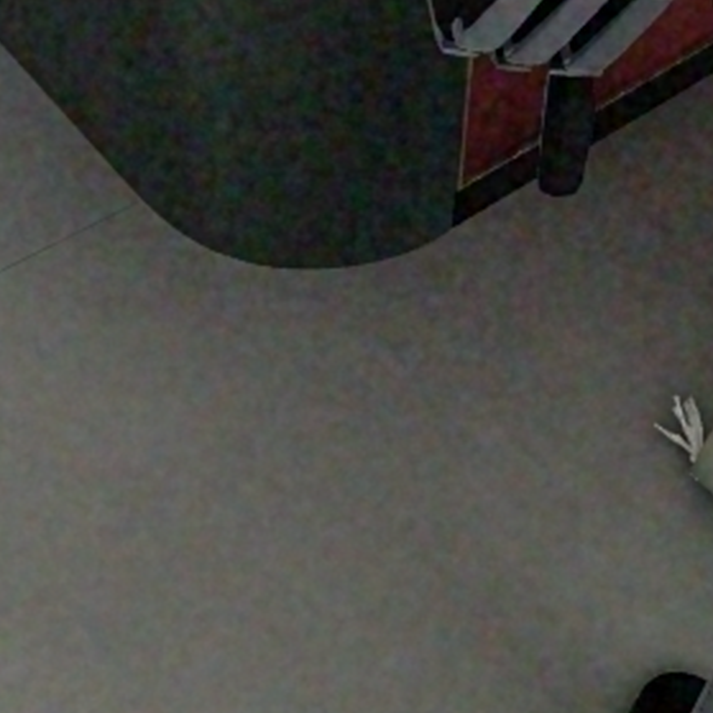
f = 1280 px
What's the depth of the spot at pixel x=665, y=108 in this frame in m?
The spot at pixel x=665, y=108 sits about 1.144 m away.
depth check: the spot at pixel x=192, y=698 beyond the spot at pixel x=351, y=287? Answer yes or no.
no
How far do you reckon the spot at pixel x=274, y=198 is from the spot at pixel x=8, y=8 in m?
They're about 0.333 m apart.
